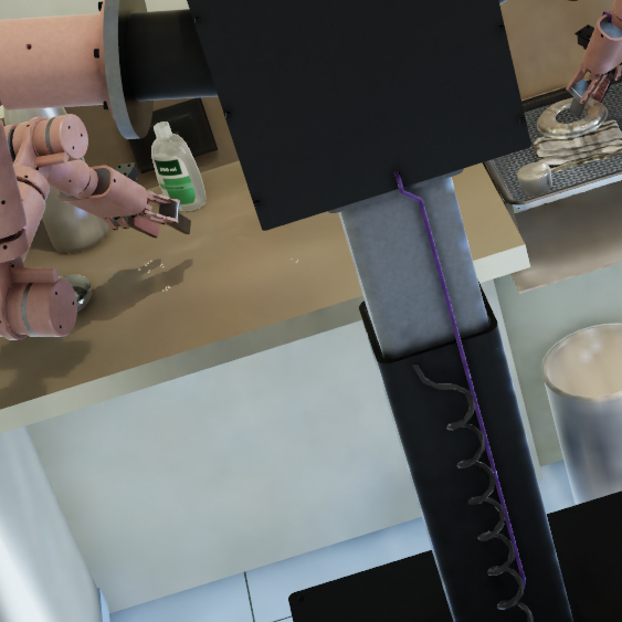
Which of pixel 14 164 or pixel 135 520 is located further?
pixel 135 520

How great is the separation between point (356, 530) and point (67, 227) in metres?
0.85

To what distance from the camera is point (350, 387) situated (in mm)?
3032

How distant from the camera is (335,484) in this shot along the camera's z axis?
10.274ft

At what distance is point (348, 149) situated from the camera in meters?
1.86

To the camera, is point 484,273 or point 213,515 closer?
point 484,273

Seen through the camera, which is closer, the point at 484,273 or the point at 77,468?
the point at 484,273

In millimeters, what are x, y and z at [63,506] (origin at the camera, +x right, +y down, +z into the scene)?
(-414, 327, 3068)

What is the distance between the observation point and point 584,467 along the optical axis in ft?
9.82

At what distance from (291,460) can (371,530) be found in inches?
8.60

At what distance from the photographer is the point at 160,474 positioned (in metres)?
3.06

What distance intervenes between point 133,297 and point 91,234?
7.09 inches

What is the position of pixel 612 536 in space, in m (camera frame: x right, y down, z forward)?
(0.419, 0.313, 2.558)

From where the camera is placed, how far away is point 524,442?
2.12 metres

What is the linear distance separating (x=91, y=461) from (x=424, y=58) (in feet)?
4.57

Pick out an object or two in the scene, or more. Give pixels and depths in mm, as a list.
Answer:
- waste bin (593,404): 2902 mm
- round metal ashtray (563,132): 2602 mm
- clear soap bottle (178,186): 2664 mm

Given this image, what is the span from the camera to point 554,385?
303.5 centimetres

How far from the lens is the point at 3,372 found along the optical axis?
2462mm
